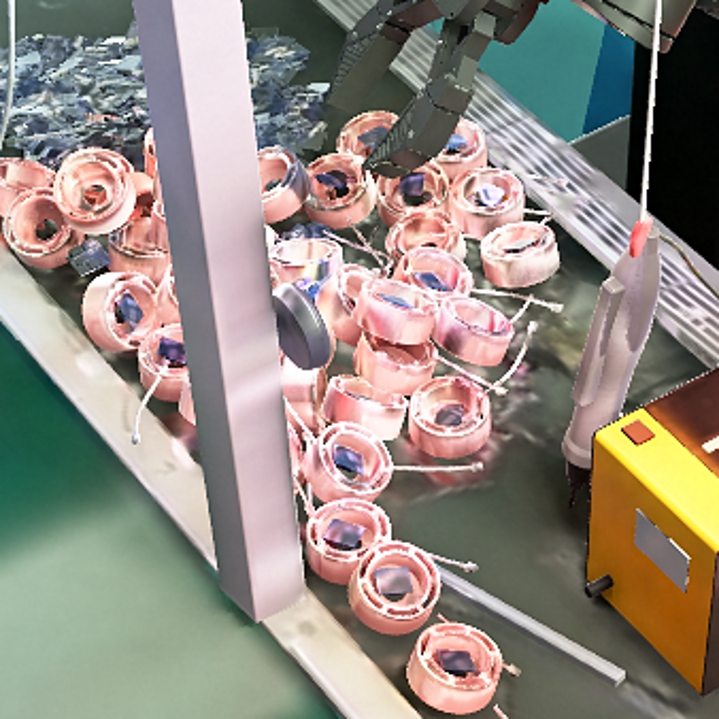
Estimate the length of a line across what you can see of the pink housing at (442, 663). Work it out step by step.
True span ≈ 5.5 cm
Edge pixels: (412, 654), (497, 682)
Apparent span = sqrt((497 - 412)^2 + (682 - 654)^2) = 89 px
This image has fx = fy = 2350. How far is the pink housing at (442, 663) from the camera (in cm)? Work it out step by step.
Distance = focal length * true span / apparent span = 2350 * 5.5 / 89 = 145.2 cm
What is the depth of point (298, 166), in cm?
175.7
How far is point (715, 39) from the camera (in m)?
2.017
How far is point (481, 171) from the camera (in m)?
1.788
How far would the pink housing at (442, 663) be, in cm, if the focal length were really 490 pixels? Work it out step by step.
Distance = focal length * true span / apparent span = 490 * 5.5 / 89 = 30.3 cm
